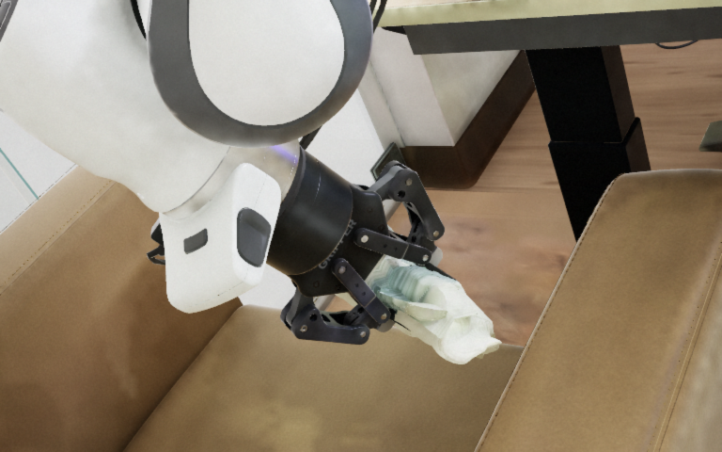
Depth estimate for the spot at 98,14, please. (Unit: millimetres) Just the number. 432
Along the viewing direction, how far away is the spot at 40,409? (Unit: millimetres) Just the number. 911
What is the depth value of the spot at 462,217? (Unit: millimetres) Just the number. 1869
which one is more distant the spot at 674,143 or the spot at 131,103 spot at 674,143
